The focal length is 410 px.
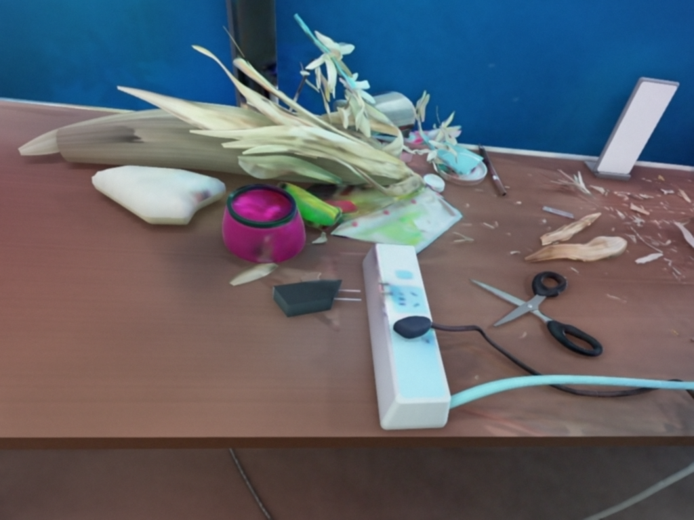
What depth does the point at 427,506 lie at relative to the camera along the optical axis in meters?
0.977

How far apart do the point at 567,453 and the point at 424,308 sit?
3.365 ft

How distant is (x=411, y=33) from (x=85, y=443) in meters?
0.614

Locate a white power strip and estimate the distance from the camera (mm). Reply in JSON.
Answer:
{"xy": [408, 405], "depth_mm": 324}

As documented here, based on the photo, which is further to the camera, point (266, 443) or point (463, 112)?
point (463, 112)

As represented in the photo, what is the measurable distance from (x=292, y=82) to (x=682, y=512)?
1.402 meters

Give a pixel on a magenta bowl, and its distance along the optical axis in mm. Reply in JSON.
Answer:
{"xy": [263, 217], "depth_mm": 428}

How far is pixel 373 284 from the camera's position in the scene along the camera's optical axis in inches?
16.55

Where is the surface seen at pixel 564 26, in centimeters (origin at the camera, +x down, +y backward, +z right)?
(-34.1, -59.0, 31.6)

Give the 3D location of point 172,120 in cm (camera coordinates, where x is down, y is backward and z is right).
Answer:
(-17.3, -50.1, -21.6)

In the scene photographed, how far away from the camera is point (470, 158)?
66.0 centimetres

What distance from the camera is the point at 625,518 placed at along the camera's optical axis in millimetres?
1023

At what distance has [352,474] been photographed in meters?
1.002

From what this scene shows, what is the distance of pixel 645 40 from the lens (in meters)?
0.613

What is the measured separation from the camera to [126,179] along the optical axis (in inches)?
17.70

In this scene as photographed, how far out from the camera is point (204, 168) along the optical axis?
0.525 metres

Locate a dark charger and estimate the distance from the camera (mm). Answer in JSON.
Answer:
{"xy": [299, 298], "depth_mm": 397}

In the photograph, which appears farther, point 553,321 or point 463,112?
point 463,112

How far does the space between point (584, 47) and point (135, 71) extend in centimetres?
67.0

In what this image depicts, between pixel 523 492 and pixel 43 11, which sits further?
pixel 523 492
